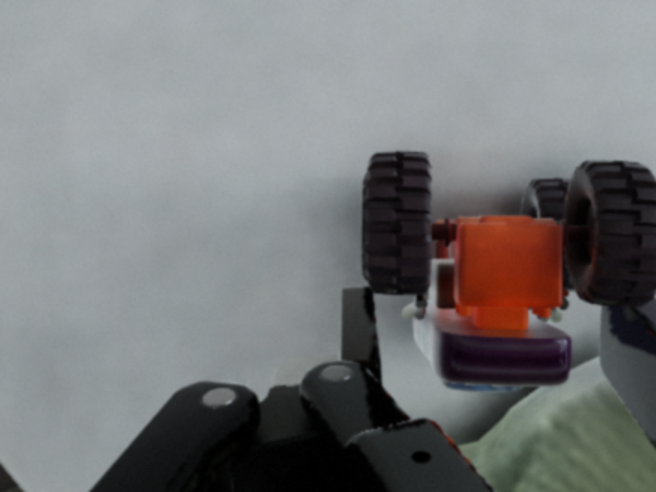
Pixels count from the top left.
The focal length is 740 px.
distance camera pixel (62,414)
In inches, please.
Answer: 8.3 in
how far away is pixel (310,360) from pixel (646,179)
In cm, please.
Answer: 6.8 cm
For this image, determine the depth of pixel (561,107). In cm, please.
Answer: 18.4 cm
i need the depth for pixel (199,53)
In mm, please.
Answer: 183 mm
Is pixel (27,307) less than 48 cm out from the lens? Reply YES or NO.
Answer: YES
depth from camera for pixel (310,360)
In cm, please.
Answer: 13.5 cm
